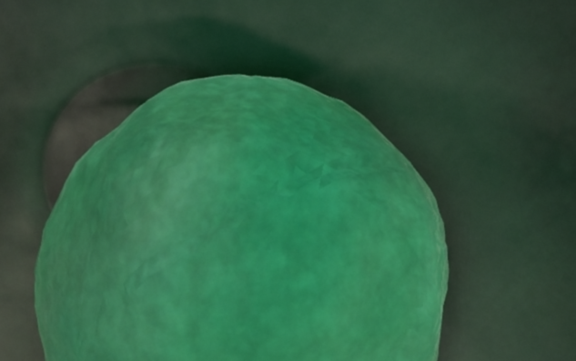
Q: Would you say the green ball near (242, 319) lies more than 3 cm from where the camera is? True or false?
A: true
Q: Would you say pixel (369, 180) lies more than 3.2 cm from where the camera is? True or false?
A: true
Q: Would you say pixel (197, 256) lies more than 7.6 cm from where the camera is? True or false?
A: false
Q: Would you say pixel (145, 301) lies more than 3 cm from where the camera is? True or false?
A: true
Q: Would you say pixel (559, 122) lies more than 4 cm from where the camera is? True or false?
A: true
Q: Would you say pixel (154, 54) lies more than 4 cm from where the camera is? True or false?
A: true
